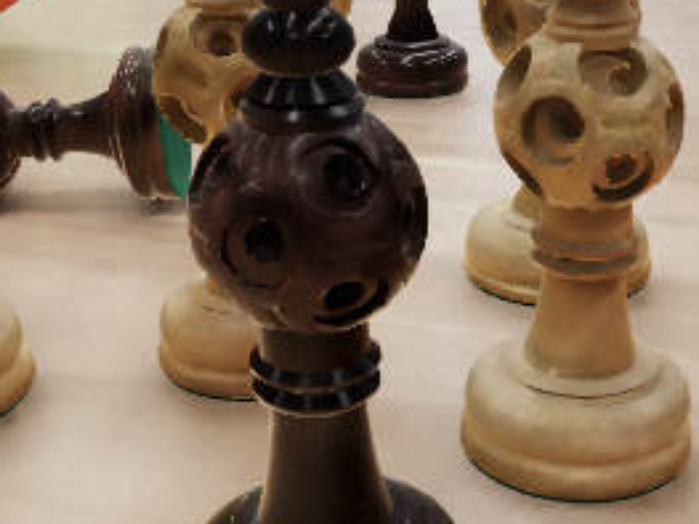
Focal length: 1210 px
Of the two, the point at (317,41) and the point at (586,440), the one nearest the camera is the point at (317,41).
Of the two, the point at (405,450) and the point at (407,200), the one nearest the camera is the point at (407,200).
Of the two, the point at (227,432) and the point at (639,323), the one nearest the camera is the point at (227,432).
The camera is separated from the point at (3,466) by 15.3 cm.
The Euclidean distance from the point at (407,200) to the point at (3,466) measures 7.5 cm.
